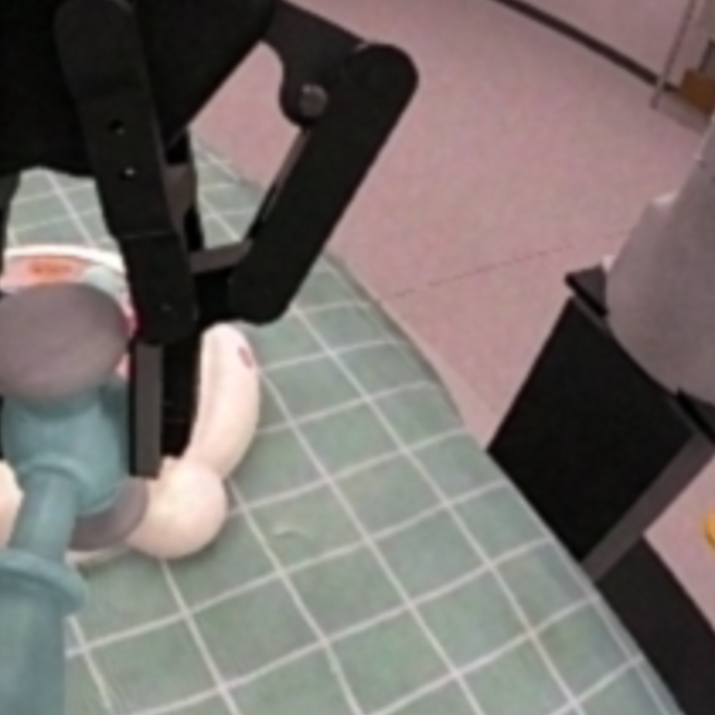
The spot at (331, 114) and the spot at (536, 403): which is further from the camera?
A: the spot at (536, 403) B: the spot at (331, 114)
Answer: A
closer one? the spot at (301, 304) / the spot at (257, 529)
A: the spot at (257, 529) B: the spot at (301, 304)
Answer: A
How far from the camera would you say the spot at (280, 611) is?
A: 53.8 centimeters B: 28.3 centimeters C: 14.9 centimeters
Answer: B
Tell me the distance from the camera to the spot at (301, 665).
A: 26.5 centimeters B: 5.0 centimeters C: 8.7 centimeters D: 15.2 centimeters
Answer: A
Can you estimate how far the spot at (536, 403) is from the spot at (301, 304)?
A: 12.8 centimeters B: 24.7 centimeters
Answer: B
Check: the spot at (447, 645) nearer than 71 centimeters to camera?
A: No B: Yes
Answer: B
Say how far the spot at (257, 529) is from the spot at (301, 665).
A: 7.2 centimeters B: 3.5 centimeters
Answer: A
